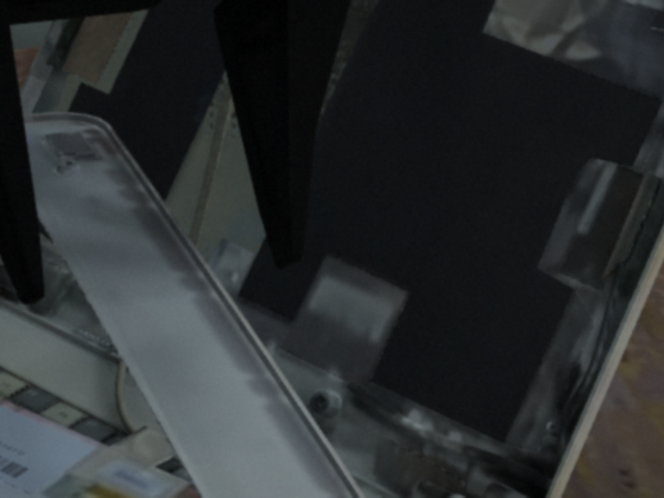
[request] How far does the spot at pixel (123, 50) lie from the point of view of this shot?
[reply] That's 815 millimetres.
[request] Range to the spot at pixel (599, 414)?
[reply] The camera is 799 millimetres from the spot at pixel (599, 414).
[request] Range to the spot at pixel (635, 143)?
[reply] About 694 millimetres from the camera.
[request] need distance the spot at pixel (436, 219) to the spot at pixel (118, 85)
[reply] roughly 146 millimetres
[request] Estimate the distance between the camera and the spot at pixel (35, 154).
[reply] About 620 millimetres from the camera.
[request] Estimate depth: the spot at pixel (118, 85).
[reply] I'd estimate 811 millimetres.
[request] Which has the larger depth value, the spot at pixel (60, 212) or the spot at pixel (436, 219)?
[reply] It would be the spot at pixel (436, 219).
